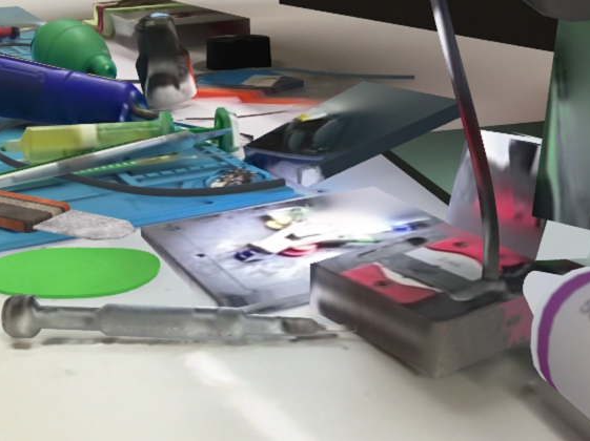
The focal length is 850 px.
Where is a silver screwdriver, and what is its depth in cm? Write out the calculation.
Pixel: (199, 324)
Edge pixels: (1, 315), (315, 320)
Size in pixels = sqrt((315 - 1)^2 + (320 - 315)^2) = 314 px
Real size: about 10.4 cm
Distance from the camera = focal length * real size / size in pixels = 850 * 10.4 / 314 = 28.2 cm
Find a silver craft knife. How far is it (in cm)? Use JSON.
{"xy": [39, 172], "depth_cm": 43.7}
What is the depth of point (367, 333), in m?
0.277
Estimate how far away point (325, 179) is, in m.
0.422
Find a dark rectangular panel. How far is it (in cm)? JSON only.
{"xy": [313, 159], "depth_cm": 42.7}
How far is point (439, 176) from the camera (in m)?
0.418
